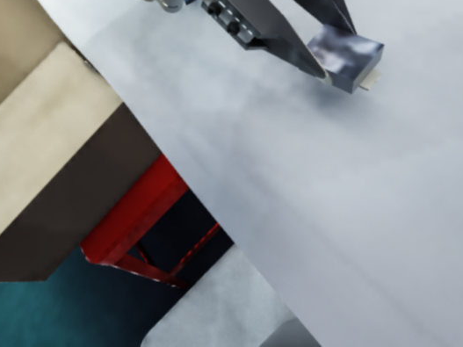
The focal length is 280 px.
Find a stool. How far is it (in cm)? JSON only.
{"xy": [156, 199], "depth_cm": 55.6}
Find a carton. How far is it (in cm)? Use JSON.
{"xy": [19, 191], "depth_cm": 46.2}
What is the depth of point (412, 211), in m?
0.115
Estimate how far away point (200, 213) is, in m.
0.966
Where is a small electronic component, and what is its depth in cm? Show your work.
Location: (329, 46)
Opposite edges: (334, 86), (353, 33)
Span in the image = sqrt((353 - 334)^2 + (86 - 33)^2) = 56 px
Actual span ≈ 2.2 cm
Depth = focal length * actual span / span in the image = 280 * 2.2 / 56 = 11.0 cm
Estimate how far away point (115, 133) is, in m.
0.477
